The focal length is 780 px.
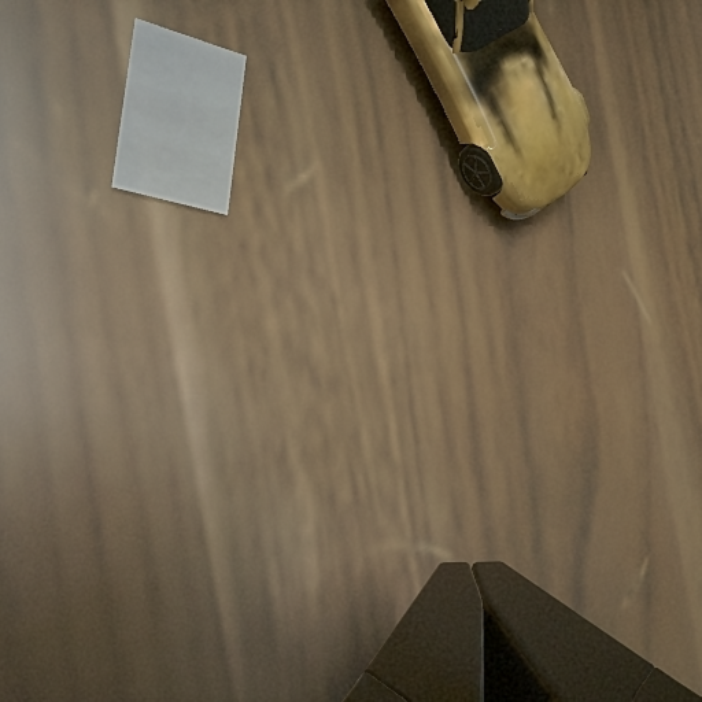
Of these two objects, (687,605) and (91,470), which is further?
(687,605)

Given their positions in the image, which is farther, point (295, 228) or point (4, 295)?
point (295, 228)

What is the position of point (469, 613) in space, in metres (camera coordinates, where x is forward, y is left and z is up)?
(0.085, -0.013, -0.029)

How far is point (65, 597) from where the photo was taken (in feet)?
0.376

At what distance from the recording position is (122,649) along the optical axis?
118 mm

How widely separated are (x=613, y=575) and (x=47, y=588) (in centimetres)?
11.4

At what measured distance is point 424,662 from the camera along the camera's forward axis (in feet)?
0.240

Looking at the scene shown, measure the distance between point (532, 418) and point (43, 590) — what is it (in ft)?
0.315

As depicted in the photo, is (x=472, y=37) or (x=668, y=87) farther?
(x=668, y=87)

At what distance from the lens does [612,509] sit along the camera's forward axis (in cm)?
16.7

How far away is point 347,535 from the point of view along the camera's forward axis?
13.7cm

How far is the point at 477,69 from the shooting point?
0.143 m

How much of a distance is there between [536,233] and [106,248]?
3.47 inches

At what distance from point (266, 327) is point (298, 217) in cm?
2.1

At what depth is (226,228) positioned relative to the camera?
0.131 meters

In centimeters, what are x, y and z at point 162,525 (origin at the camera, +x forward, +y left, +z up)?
(12.2, 3.0, -2.7)

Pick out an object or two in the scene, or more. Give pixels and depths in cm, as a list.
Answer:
- yellow toy car (529, 130): 14.8 cm

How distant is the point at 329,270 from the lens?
0.139 metres
